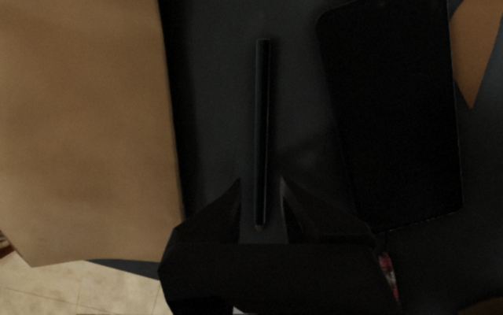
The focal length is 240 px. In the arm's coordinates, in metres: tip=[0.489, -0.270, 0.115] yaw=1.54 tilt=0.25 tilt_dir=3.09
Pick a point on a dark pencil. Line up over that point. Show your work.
Dark pencil: pixel (262, 100)
Where the gripper would land: (259, 174)
Gap right in the image ~ 0.001 m
Gap up in the image ~ 0.053 m
Image right, in the arm's axes = (cos(yaw), sin(yaw)) = (cos(1.54), sin(1.54)) = (0.031, 1.000)
Image up, in the arm's axes = (-sin(yaw), cos(yaw)) = (-1.000, 0.031)
Move = gap right * image right + gap up * image up = 0.001 * (0.031, 1.000) + 0.053 * (-1.000, 0.031) = (-0.053, 0.003) m
New position = tip + move = (0.489, -0.270) + (-0.053, 0.003) = (0.436, -0.267) m
Distance to move = sqrt((-0.053)**2 + 0.003**2) = 0.053 m
Lined up before the move (within 0.02 m)? 0.053 >= 0.02, so no
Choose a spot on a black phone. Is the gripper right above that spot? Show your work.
Black phone: pixel (404, 146)
Where the gripper would land: (259, 174)
Gap right in the image ~ 0.102 m
Gap up in the image ~ 0.021 m
Image right, in the arm's axes = (cos(yaw), sin(yaw)) = (cos(1.54), sin(1.54)) = (0.031, 1.000)
Image up, in the arm's axes = (-sin(yaw), cos(yaw)) = (-1.000, 0.031)
Move = gap right * image right + gap up * image up = 0.102 * (0.031, 1.000) + 0.021 * (-1.000, 0.031) = (-0.018, 0.103) m
New position = tip + move = (0.489, -0.270) + (-0.018, 0.103) = (0.471, -0.167) m
Distance to move = sqrt((-0.018)**2 + 0.103**2) = 0.105 m
Lined up (within 0.02 m)? 0.105 >= 0.02, so no
